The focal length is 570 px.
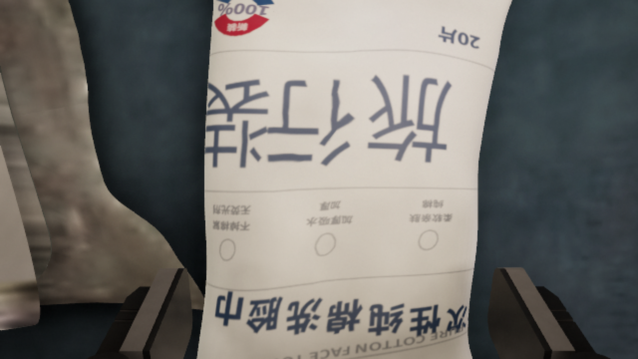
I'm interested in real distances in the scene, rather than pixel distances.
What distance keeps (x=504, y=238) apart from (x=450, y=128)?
2.45 inches

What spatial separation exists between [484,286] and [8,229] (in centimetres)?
16.4

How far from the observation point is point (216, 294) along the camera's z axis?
17.5 centimetres

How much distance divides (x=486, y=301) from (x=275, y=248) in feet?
0.291

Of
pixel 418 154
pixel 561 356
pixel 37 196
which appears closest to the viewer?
pixel 561 356

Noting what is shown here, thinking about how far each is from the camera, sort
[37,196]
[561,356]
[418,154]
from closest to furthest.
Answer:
[561,356], [418,154], [37,196]

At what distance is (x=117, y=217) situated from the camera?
7.72 inches

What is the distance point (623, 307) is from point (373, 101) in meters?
0.127

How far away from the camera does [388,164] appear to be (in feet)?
0.552

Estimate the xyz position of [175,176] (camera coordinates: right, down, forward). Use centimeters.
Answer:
(-5.3, -0.1, 21.2)

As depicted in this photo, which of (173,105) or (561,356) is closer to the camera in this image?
(561,356)

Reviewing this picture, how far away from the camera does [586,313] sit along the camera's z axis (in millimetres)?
210

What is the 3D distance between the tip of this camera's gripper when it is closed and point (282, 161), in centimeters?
4.0

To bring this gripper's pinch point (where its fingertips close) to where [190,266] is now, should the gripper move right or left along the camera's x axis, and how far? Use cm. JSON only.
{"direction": "left", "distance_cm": 5.4}

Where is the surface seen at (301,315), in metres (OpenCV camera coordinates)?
(-0.005, 0.040, 0.166)

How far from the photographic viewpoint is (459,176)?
17.2 centimetres

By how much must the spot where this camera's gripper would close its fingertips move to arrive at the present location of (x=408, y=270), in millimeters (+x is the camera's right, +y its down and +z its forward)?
(20, -4, 1)

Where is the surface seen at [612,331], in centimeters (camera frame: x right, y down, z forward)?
(10.8, 5.6, 21.0)

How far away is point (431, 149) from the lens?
16.9 centimetres

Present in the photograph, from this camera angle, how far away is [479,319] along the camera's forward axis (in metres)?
0.210

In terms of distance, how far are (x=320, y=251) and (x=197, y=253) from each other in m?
0.063

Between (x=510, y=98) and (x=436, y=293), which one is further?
(x=510, y=98)

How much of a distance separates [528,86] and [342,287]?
10.8cm

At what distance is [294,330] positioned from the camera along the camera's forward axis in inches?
6.53

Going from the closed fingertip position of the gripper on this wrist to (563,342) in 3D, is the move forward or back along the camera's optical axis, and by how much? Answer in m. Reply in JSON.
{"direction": "back", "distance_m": 0.041}

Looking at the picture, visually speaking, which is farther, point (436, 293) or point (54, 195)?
point (54, 195)

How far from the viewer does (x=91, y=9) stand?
0.213 m
